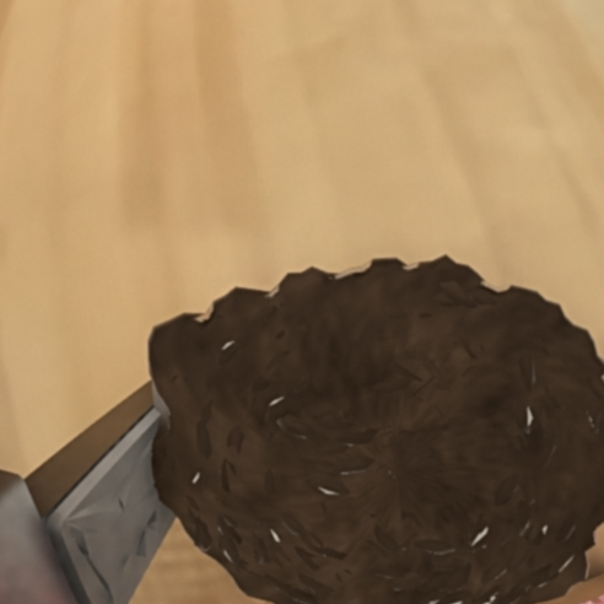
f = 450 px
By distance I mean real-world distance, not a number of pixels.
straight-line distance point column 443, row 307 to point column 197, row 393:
3.0 cm
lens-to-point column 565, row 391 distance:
4.3 cm
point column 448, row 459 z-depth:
4.5 cm
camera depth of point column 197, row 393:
5.1 cm
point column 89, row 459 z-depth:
4.5 cm
